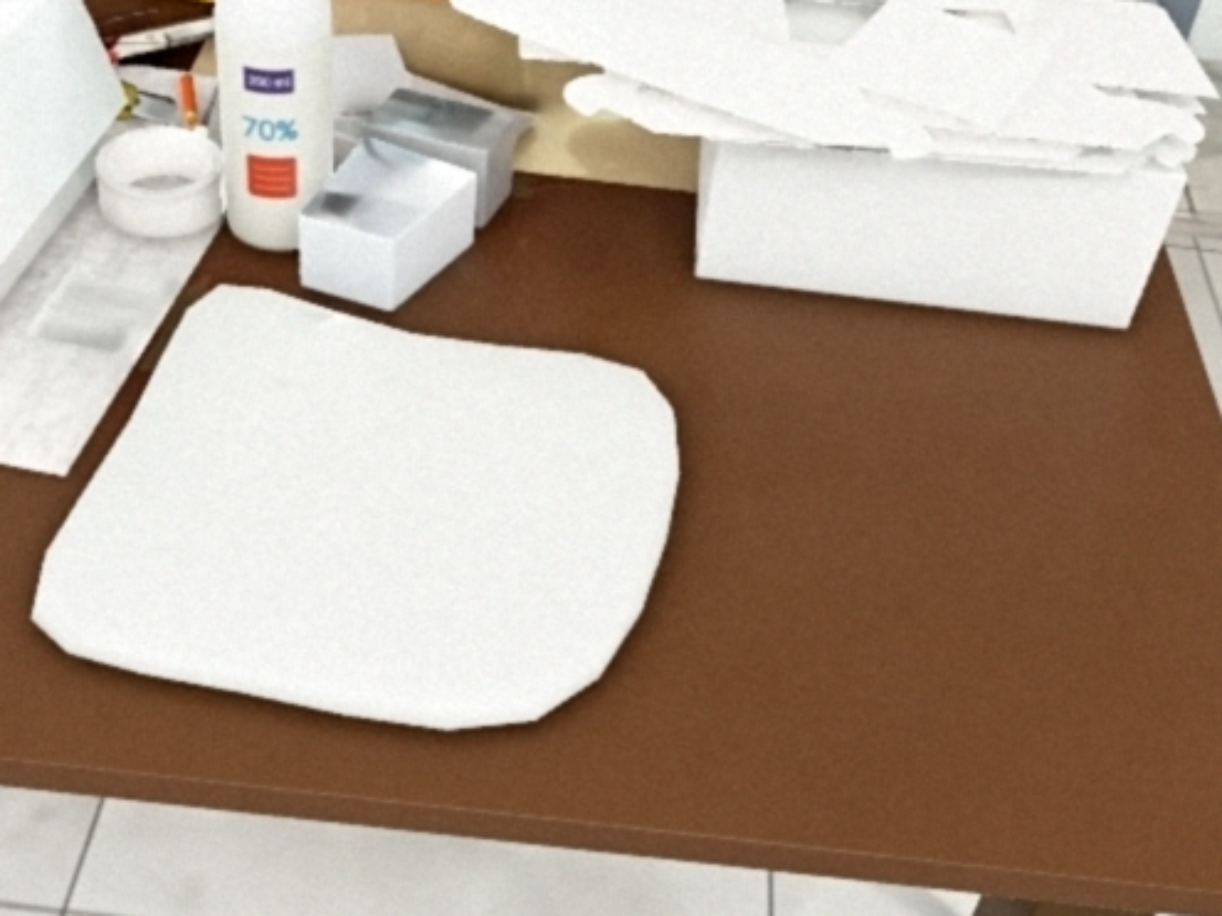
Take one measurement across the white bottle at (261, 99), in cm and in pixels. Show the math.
Physical span ≈ 5.3 cm
Edges: (220, 101), (333, 97)
Apparent span = √((333 − 220)² + (101 − 97)²) = 113 px
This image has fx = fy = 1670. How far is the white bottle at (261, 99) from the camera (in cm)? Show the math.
Distance from the camera = focal length × physical span / apparent span = 1670 × 5.3 / 113 = 78.3 cm
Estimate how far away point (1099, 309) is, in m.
0.85
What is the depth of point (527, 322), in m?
0.82
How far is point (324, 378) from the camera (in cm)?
74.8
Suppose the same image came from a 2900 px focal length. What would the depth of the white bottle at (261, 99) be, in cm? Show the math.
Distance from the camera = focal length × physical span / apparent span = 2900 × 5.3 / 113 = 136.0 cm
